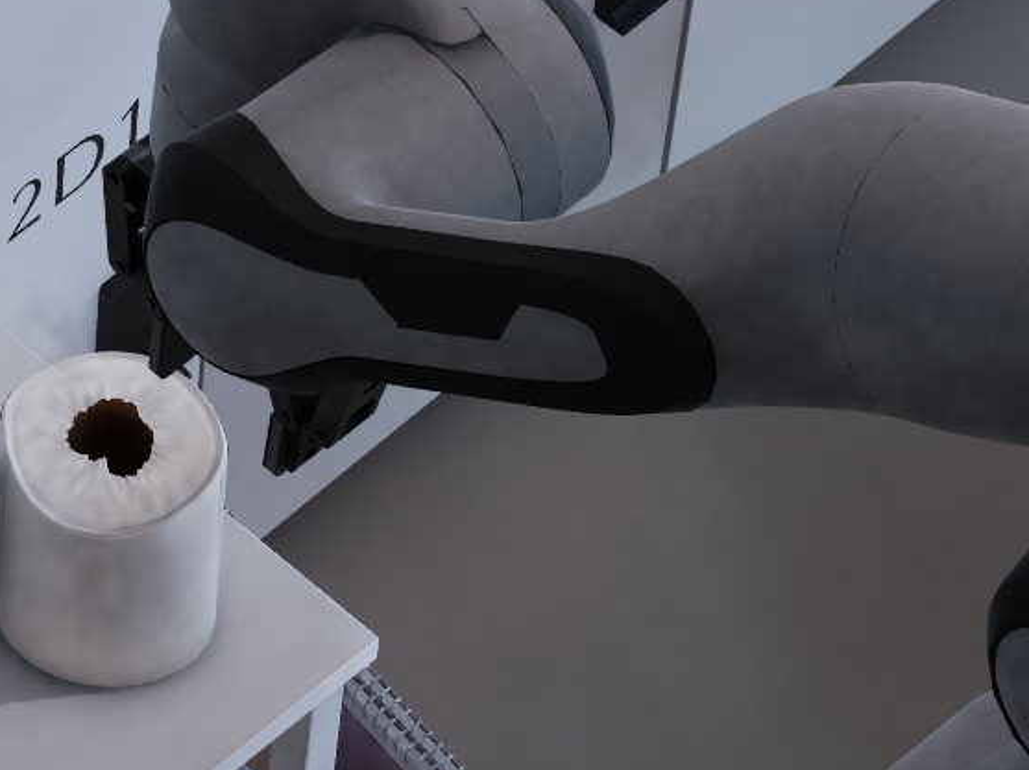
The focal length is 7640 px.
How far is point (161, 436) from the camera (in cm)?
314.0
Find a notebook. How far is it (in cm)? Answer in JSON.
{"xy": [405, 722], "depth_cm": 343.6}
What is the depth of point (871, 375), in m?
2.48
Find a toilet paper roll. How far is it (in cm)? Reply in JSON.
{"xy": [80, 488], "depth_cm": 312.3}
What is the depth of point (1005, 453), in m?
4.24
